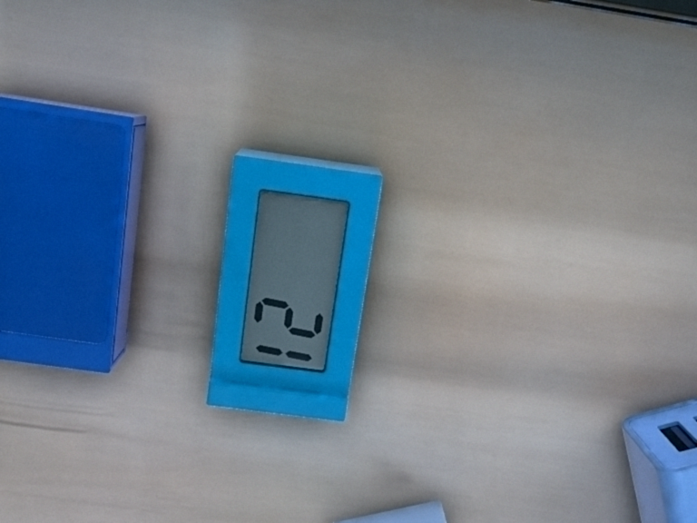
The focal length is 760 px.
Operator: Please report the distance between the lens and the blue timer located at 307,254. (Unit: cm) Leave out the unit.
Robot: 17.6
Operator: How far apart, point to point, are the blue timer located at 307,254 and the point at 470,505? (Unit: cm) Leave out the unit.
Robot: 8.8
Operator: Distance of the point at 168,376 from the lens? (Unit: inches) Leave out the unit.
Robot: 7.8
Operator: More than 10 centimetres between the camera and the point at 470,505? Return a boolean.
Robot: true
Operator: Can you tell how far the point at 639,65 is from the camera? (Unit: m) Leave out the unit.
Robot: 0.180
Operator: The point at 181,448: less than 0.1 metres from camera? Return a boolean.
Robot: false
